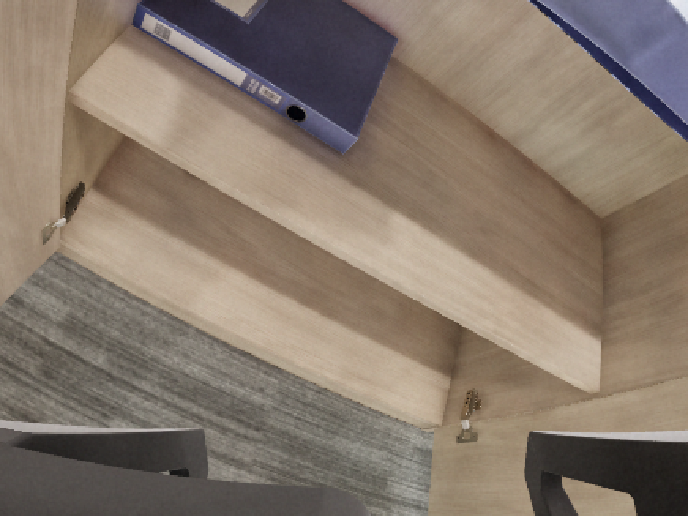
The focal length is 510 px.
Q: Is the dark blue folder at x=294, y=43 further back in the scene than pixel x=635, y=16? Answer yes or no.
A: Yes
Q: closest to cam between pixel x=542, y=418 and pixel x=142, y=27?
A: Should be pixel x=142, y=27.
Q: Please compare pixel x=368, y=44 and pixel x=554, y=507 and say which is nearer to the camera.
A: Pixel x=554, y=507 is the nearer one.
